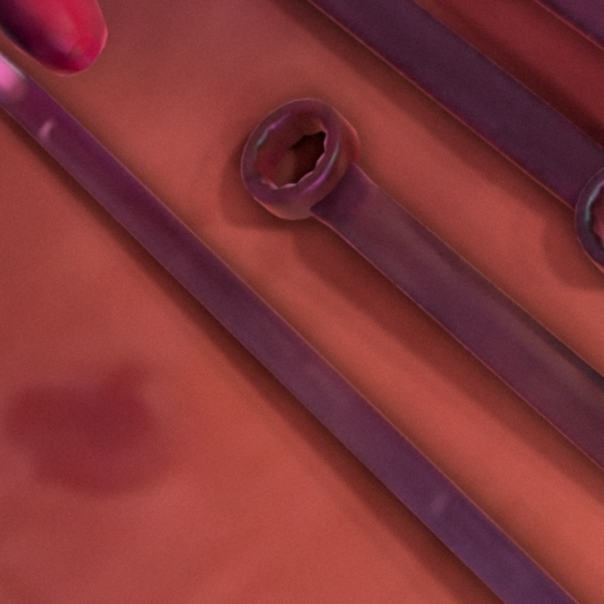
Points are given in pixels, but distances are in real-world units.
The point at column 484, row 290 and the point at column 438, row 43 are 4.6 cm apart.
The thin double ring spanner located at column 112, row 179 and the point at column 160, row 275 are 1.9 cm apart.
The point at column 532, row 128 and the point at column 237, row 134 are 5.7 cm apart.
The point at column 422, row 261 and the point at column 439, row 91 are 3.1 cm apart.
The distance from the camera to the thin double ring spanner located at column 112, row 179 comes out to 34.9 cm.
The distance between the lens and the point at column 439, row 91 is 32.6 cm.
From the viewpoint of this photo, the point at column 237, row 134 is 34.7 cm away.
